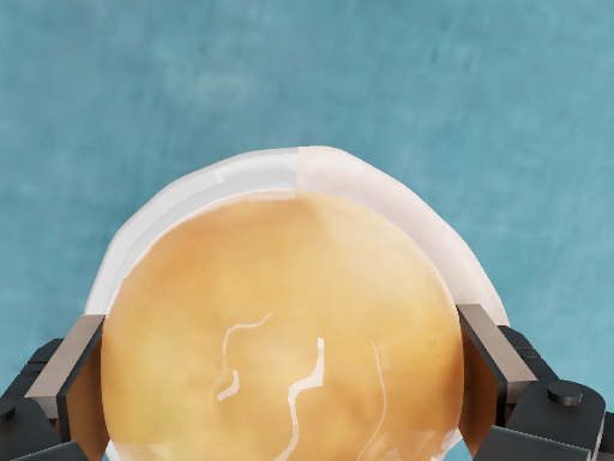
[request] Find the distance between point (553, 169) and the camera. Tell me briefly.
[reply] 28.3 cm.
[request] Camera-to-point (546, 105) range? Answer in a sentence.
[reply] It's 27.7 cm away.
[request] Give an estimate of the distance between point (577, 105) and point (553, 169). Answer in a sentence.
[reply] That's roughly 2.7 cm.
